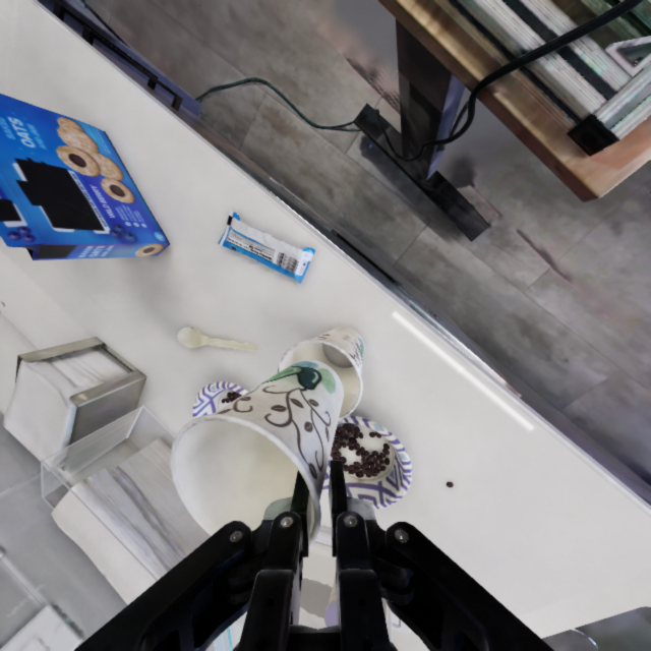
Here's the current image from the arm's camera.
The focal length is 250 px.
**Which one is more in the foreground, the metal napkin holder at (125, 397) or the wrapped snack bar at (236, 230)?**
the wrapped snack bar

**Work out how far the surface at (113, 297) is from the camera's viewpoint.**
47.0 cm

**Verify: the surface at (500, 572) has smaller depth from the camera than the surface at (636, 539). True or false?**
false

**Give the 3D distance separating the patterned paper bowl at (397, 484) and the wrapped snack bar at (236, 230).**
41.0 cm

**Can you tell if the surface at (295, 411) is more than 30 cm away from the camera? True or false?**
false

